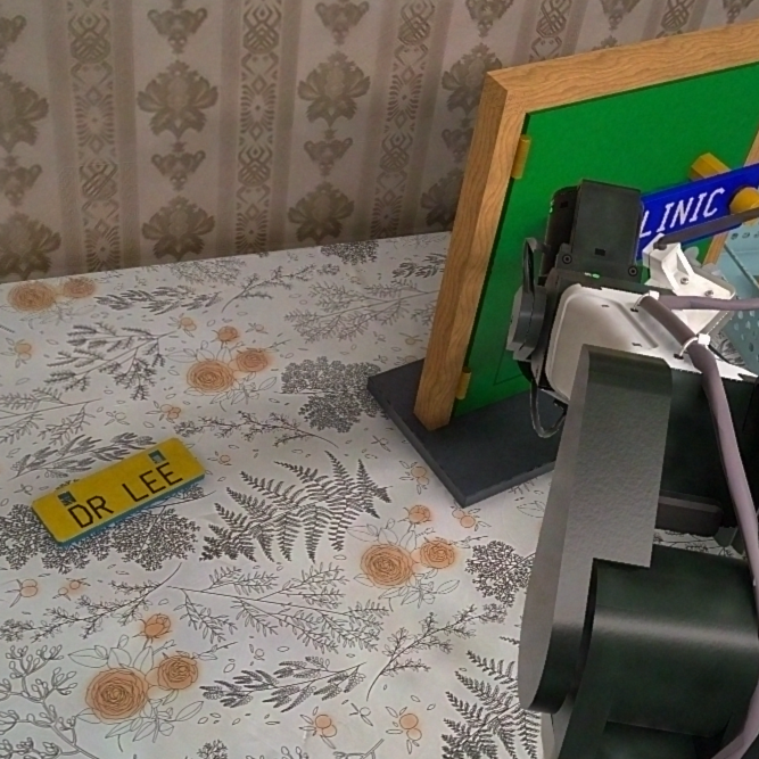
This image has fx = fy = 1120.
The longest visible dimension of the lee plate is 12.5 cm.
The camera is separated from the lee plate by 82.8 cm.
